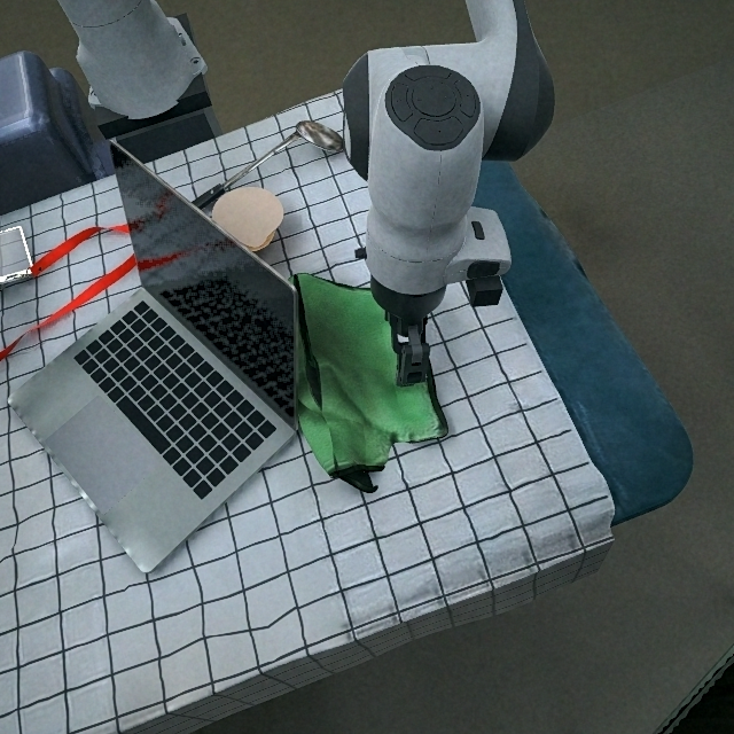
Prompt: Where along the depth axis is the point at x=496, y=31, counting from the camera? Report lengths in cm.
Response: 57.1 centimeters.

Prompt: Estimate depth: the point at x=565, y=530. Report lengths in cm.
Response: 65.6 centimeters.

Prompt: Range to the grey laptop at pixel x=210, y=345? Report lengths in cm.
Response: 79.0 centimeters.

